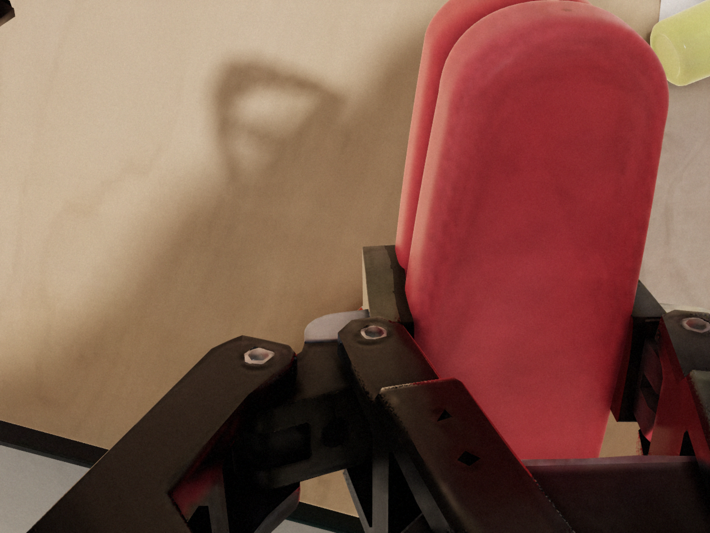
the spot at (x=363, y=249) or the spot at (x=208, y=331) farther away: the spot at (x=208, y=331)
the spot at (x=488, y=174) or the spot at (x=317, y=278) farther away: the spot at (x=317, y=278)
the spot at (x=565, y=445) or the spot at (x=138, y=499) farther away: the spot at (x=565, y=445)
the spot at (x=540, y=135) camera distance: 111 mm
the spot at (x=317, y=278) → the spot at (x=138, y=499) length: 210 mm
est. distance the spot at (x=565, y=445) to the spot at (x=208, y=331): 189 mm
